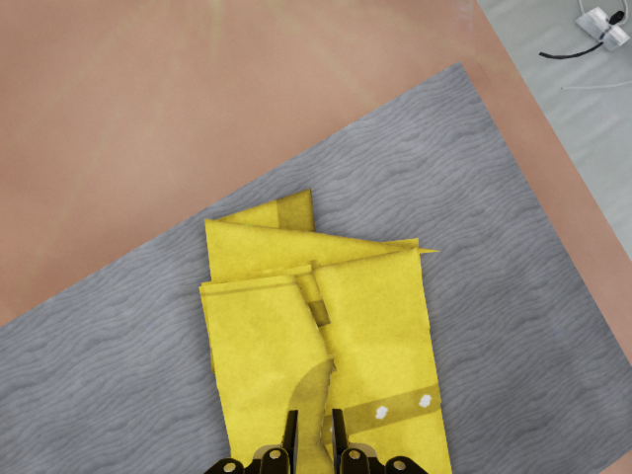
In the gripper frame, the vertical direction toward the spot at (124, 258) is up.
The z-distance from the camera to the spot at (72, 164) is 29.2 cm.
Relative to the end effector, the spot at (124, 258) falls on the left.
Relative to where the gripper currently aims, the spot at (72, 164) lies 25.1 cm left and 19.3 cm up.
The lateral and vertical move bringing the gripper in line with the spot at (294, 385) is 1.4 cm left and 1.1 cm up.
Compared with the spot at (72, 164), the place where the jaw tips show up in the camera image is lower.
